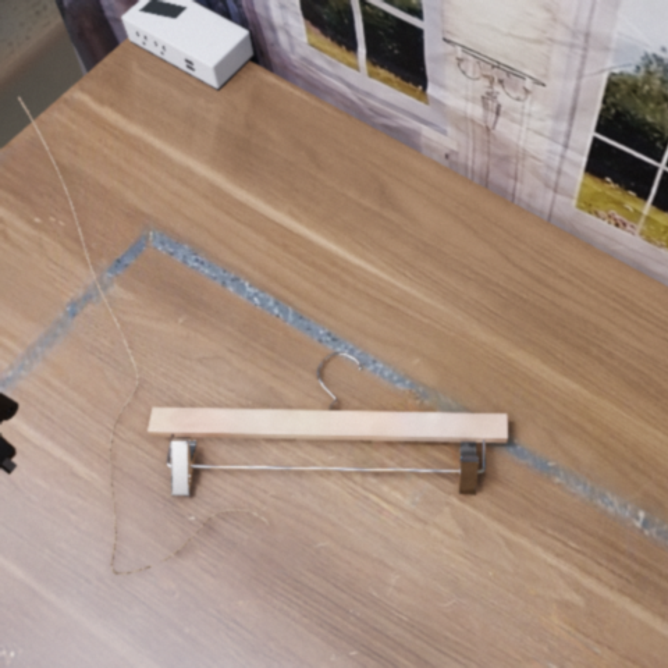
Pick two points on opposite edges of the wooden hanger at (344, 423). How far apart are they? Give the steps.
Actual size ≈ 35.2 cm
Edge pixels: (149, 425), (507, 423)
Size in pixels = √((507 − 149)² + (425 − 423)²) = 358 px
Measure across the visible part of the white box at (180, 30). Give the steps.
Actual size ≈ 14.9 cm
Edge pixels: (135, 5), (244, 66)
Size in pixels = √((244 − 135)² + (66 − 5)²) = 125 px
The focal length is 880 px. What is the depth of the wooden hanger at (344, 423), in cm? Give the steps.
Distance = focal length × actual size ÷ size in pixels = 880 × 35.2 ÷ 358 = 86.5 cm
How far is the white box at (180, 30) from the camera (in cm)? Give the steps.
Distance = focal length × actual size ÷ size in pixels = 880 × 14.9 ÷ 125 = 104.9 cm
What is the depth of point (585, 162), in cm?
90.1
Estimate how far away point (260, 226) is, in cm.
99.3
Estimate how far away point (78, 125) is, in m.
1.045
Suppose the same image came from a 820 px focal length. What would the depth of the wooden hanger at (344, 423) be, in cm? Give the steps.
Distance = focal length × actual size ÷ size in pixels = 820 × 35.2 ÷ 358 = 80.6 cm
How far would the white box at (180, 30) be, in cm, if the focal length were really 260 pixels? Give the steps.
Distance = focal length × actual size ÷ size in pixels = 260 × 14.9 ÷ 125 = 31.0 cm
